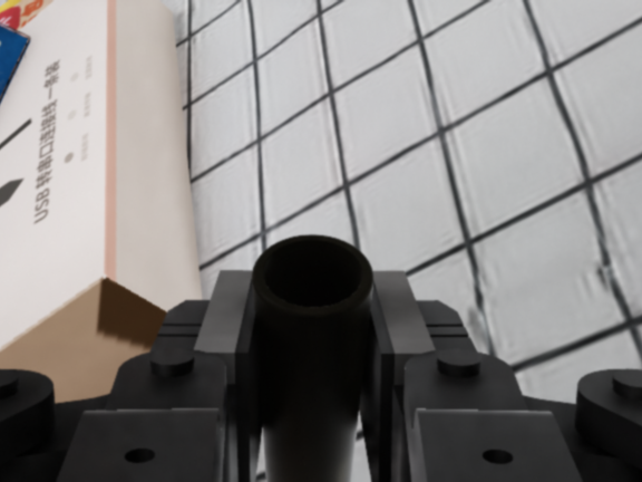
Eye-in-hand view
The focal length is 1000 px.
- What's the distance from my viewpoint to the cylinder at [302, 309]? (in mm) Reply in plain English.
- Close to 125 millimeters.
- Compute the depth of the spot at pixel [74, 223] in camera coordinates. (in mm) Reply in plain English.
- 351 millimeters or so.
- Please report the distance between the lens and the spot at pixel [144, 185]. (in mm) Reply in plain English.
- Roughly 371 millimeters.
